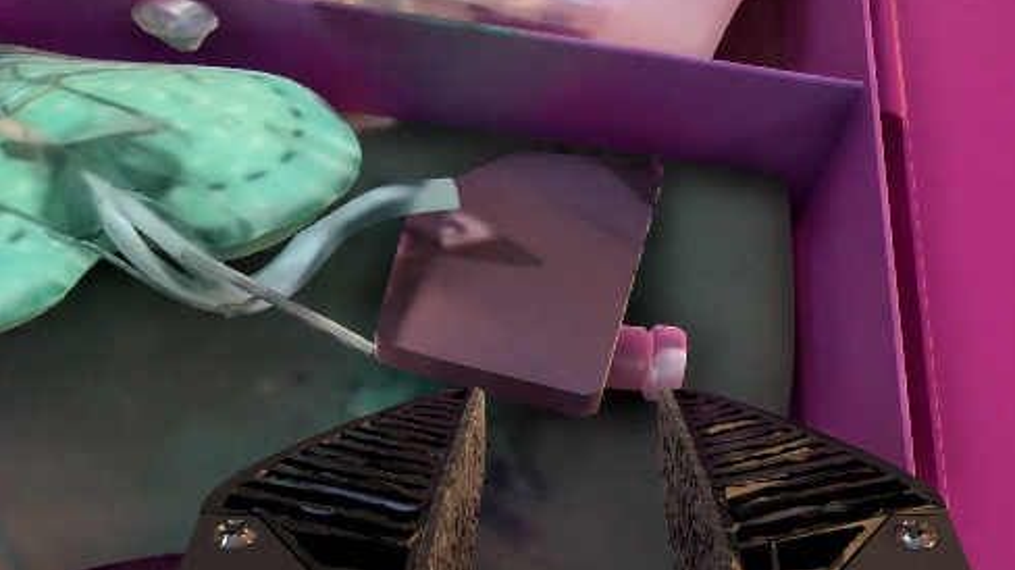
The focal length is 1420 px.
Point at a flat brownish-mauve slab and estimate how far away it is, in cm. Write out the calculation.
Location: (541, 315)
Edge pixels: (401, 231), (630, 293)
Size in the image = sqrt((630 - 401)**2 + (293 - 231)**2) = 237 px
True size ~ 4.0 cm
Distance from the camera = focal length * true size / size in the image = 1420 * 4.0 / 237 = 24.0 cm
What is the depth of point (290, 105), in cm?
23.1
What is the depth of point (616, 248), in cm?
24.3
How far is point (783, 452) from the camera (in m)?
0.172
